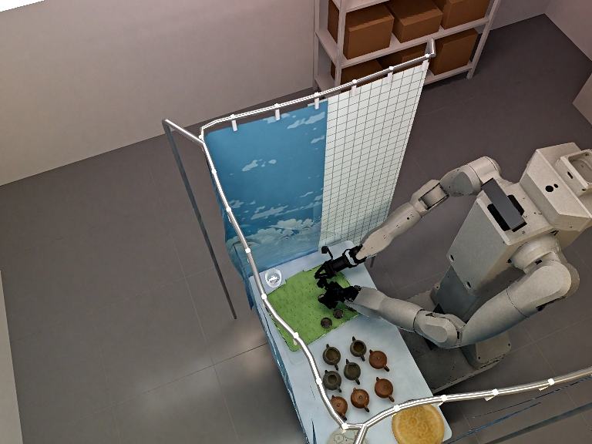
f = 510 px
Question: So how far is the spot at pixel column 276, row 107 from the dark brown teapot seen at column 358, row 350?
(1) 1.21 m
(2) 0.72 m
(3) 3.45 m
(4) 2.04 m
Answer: 1

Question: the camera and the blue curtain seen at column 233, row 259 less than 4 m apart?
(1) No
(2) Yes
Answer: 2

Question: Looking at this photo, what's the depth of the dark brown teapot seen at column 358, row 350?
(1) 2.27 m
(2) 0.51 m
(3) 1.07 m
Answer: 1

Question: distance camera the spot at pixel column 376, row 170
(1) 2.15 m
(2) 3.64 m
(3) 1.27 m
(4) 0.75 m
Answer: 1

